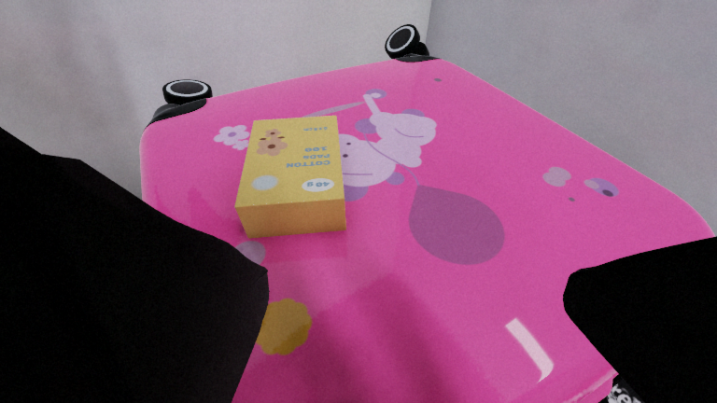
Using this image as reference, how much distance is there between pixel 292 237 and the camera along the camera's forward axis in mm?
212

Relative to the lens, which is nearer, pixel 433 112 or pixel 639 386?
pixel 639 386

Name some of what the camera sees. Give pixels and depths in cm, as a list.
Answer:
- small yellow box (294, 150): 22.4 cm

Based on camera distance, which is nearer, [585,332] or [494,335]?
[585,332]

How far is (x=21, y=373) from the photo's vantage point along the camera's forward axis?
0.092 ft

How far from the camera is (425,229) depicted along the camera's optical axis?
8.52 inches

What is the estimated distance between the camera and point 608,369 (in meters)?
0.174

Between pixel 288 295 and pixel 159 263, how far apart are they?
0.147 m

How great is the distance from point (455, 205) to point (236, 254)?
0.619 ft

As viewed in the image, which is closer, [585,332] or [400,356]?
[585,332]

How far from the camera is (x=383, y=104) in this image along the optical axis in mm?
329

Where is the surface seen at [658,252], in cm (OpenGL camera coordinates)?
(6.1, -1.0, -6.6)

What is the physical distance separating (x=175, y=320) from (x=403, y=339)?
0.140 meters

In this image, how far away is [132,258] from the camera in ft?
0.129

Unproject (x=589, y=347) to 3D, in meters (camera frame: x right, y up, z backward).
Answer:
(0.122, -0.077, -0.170)

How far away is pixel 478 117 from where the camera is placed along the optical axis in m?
0.318

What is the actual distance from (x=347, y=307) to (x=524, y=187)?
0.540 ft

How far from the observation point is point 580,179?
0.841ft
